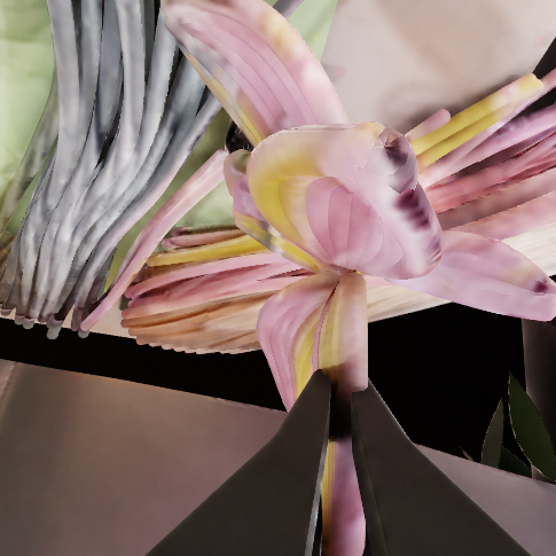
- distance camera to point column 22, row 156 (m): 0.263
- point column 248, row 441 depth from viewpoint (m): 0.237
- point column 157, row 64 observed depth (m): 0.164
- sensor-to-point column 515, row 94 distance (m): 0.199
- more remote of point column 224, row 338 and point column 221, row 530: point column 224, row 338
- point column 267, row 119 z-depth (m): 0.118
- straight-line distance point column 267, row 119 to point column 157, row 64 (m): 0.063
